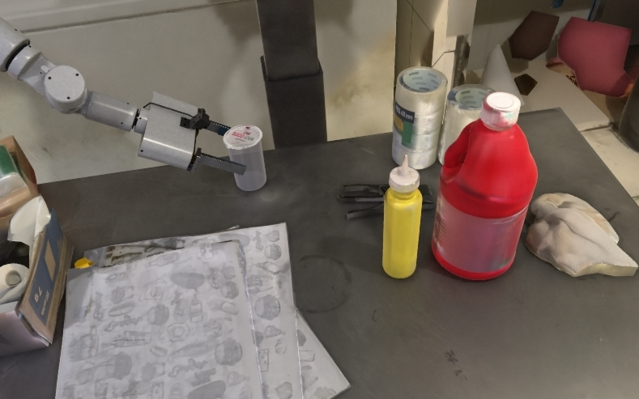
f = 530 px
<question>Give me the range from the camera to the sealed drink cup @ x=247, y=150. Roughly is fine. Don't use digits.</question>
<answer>thirty-eight inches</answer>
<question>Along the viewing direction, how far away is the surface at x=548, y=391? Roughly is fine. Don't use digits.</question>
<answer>twenty-nine inches</answer>
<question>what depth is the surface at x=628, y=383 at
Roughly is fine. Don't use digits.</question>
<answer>twenty-nine inches</answer>
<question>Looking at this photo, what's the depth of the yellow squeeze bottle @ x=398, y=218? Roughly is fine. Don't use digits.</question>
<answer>thirty inches</answer>
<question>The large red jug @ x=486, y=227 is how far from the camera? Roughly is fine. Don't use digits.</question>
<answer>thirty inches</answer>
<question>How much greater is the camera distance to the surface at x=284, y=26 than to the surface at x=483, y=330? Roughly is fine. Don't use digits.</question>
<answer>thirteen inches</answer>
